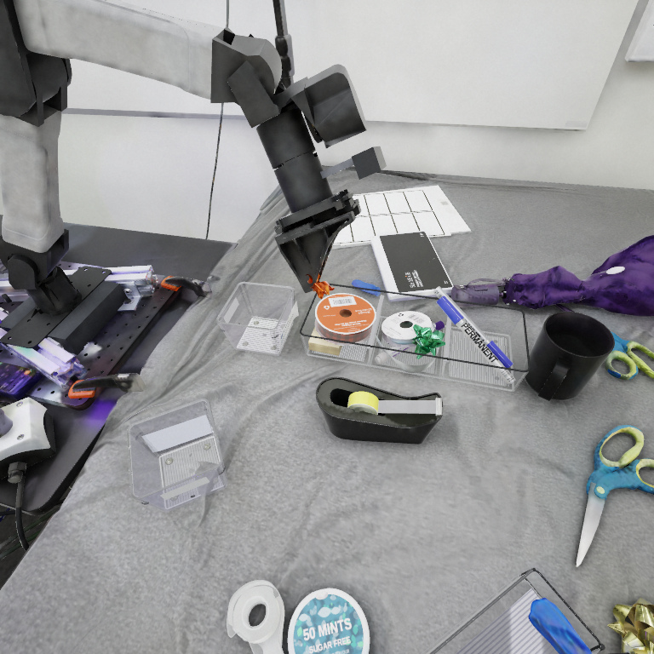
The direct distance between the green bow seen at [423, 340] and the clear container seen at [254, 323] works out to 29.6 cm.
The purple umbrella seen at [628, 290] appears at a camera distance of 63.8 cm.
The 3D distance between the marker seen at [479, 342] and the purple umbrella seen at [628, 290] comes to 28.1 cm.
